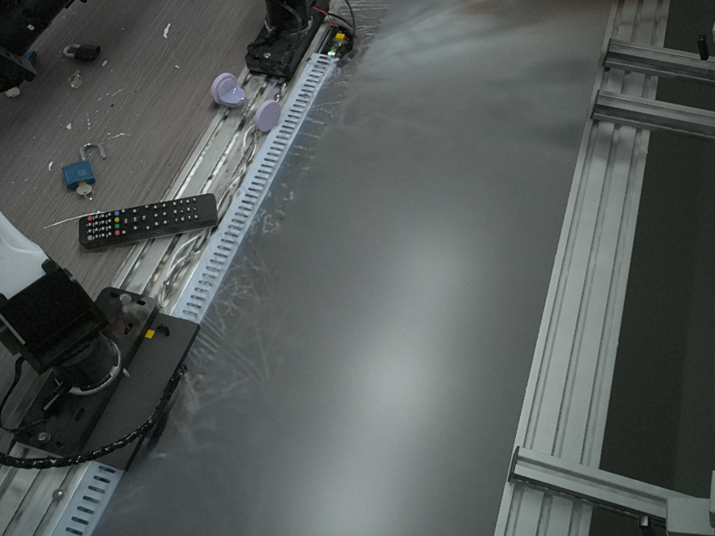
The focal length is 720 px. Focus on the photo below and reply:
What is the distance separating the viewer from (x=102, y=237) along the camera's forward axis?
2.984 feet

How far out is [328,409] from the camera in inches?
31.00

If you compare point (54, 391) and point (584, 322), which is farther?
point (584, 322)

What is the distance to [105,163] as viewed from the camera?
3.317 ft

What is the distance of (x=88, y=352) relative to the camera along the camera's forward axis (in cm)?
74.2

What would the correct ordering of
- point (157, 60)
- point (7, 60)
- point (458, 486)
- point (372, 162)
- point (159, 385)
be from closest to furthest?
point (458, 486)
point (159, 385)
point (7, 60)
point (372, 162)
point (157, 60)

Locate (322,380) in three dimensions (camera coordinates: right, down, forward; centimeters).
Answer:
(-3.9, 12.6, 80.7)

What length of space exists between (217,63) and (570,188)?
0.565 m

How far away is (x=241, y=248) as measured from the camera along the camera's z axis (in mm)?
915

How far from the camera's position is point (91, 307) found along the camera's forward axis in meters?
0.737

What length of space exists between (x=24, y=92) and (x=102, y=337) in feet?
1.723

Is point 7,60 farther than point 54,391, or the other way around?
point 7,60

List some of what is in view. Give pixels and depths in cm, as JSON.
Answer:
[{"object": "black remote control", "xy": [136, 222], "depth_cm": 92.0}, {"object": "blue padlock", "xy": [72, 182], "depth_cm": 97.3}]

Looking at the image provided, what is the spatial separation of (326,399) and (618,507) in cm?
31.8

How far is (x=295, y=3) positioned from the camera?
1062 millimetres

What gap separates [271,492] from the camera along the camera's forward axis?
73.9 cm

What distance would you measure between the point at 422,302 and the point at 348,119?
0.321 meters

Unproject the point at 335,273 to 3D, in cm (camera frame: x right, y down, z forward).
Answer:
(-2.6, 0.7, 88.8)
